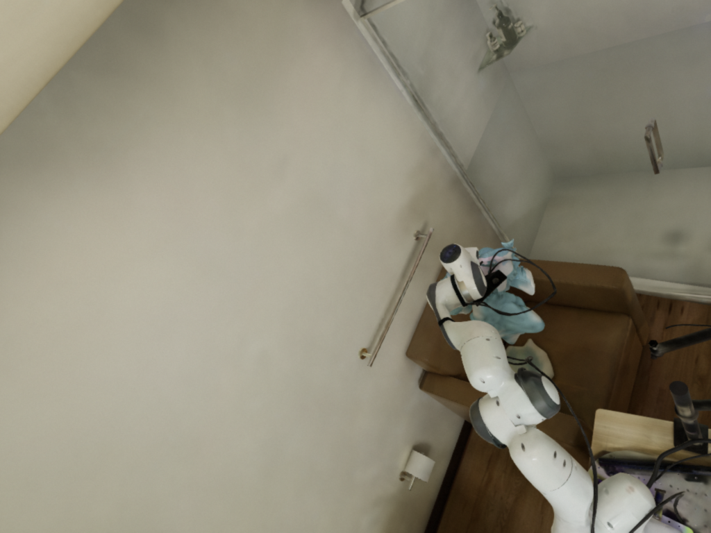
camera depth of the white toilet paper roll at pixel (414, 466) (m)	2.02
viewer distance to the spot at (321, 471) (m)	1.71
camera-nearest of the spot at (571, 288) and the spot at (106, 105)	spot at (106, 105)
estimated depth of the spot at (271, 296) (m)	1.49
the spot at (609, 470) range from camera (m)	1.33
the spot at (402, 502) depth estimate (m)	2.10
